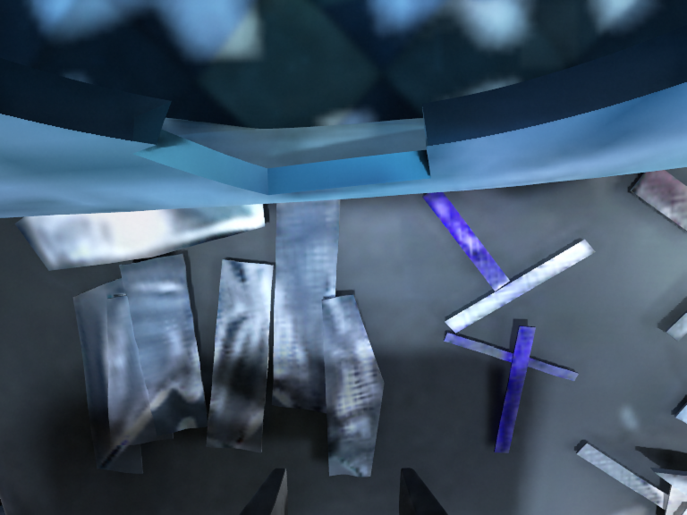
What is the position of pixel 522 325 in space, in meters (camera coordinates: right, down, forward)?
(0.047, 0.018, 0.112)

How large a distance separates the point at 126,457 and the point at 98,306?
1.92 inches

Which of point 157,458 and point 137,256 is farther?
point 157,458

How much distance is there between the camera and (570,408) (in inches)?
4.91

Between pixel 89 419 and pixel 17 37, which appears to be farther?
pixel 89 419

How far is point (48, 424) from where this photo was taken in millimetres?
128

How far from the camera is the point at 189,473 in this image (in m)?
0.13

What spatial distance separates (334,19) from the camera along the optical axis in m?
0.09

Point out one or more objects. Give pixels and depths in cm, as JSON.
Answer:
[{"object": "silver strip", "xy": [358, 409], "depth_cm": 12.2}, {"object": "purple scrap", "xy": [464, 234], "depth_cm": 10.7}]

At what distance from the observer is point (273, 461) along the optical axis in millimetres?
132

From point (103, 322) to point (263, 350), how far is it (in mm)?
43

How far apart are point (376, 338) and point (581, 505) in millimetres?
88

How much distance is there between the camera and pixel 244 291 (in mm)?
112

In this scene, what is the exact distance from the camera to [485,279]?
113mm

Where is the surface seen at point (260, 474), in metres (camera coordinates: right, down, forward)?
(-0.026, 0.067, 0.133)

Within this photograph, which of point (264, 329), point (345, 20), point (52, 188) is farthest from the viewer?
point (264, 329)

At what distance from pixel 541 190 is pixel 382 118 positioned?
43 millimetres

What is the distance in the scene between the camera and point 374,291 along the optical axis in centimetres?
11.5
